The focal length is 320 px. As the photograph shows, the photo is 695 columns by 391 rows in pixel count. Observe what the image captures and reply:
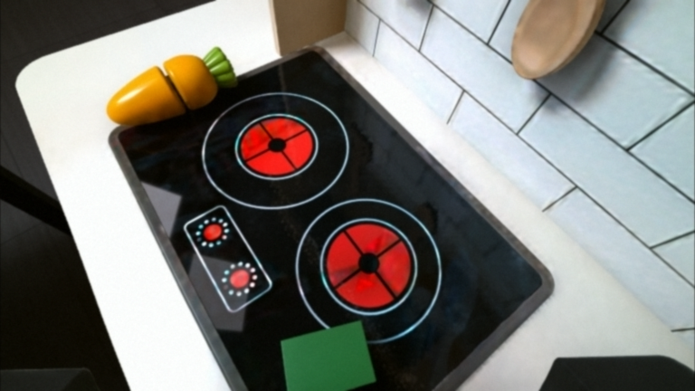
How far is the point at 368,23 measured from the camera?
287 mm

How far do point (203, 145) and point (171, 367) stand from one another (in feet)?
0.482

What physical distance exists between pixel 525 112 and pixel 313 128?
5.85 inches

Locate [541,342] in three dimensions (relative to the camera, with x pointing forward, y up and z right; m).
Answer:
(0.193, -0.088, 0.116)

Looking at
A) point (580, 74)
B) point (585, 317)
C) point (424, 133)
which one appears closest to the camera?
point (580, 74)

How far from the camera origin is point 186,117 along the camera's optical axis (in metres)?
0.253

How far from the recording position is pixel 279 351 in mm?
178

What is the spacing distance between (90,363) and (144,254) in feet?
2.189

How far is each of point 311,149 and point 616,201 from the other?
196 millimetres

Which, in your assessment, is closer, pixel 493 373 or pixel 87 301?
pixel 493 373

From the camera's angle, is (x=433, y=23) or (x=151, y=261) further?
(x=433, y=23)

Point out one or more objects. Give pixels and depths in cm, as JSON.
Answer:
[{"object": "green block", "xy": [340, 356], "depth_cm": 14.4}, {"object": "wooden spoon", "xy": [551, 44], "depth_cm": 15.5}, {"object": "toy carrot", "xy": [146, 99], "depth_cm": 22.2}]

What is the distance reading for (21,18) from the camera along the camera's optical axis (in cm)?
113.1

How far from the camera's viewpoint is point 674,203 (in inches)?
6.48

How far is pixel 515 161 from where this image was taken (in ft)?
0.764

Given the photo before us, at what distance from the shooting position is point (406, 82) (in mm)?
286

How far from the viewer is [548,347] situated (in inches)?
7.55

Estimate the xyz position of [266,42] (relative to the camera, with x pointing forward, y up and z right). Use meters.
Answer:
(0.307, 0.146, -0.077)
